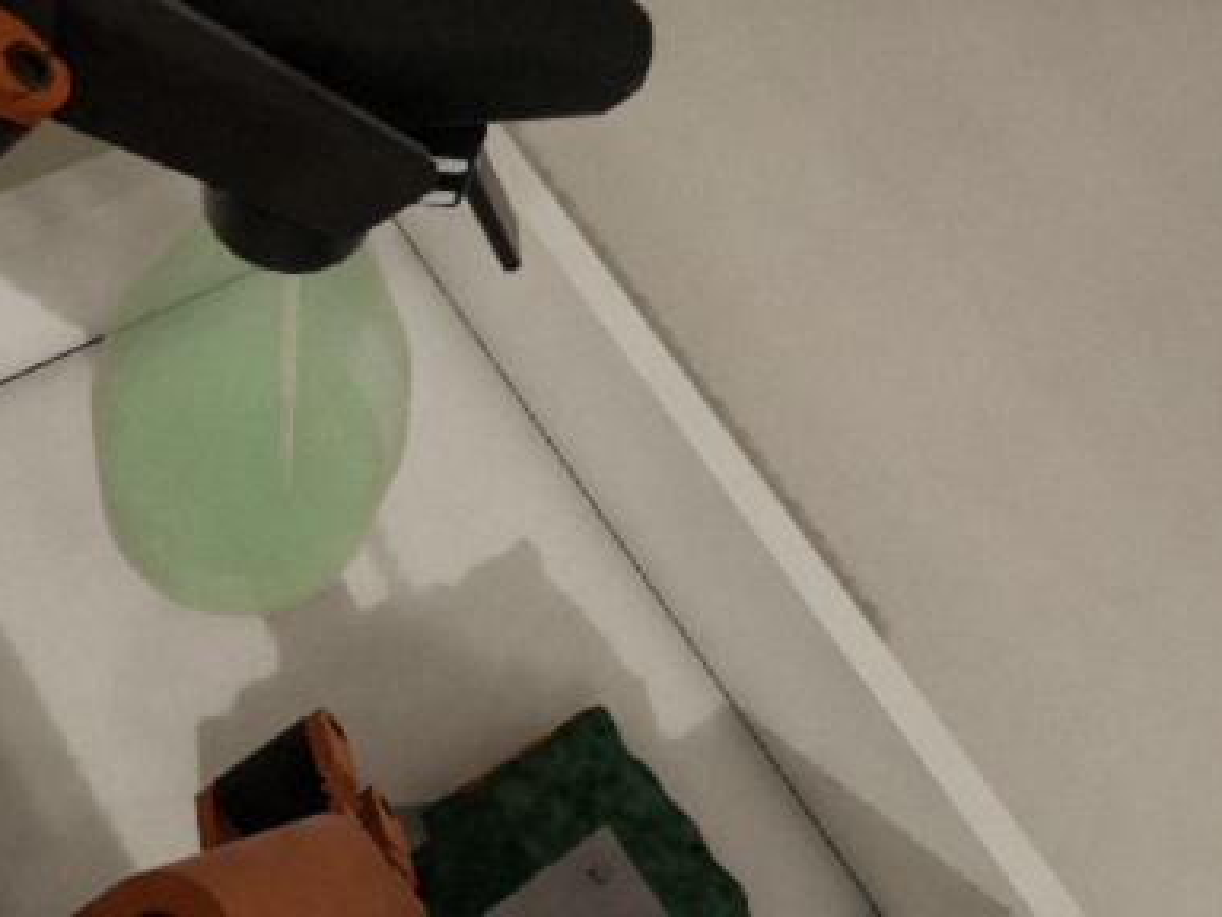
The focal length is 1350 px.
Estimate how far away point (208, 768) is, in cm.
35.1
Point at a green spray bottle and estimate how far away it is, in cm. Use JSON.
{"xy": [202, 399], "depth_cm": 27.0}
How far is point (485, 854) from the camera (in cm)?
31.6
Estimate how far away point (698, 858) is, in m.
0.326
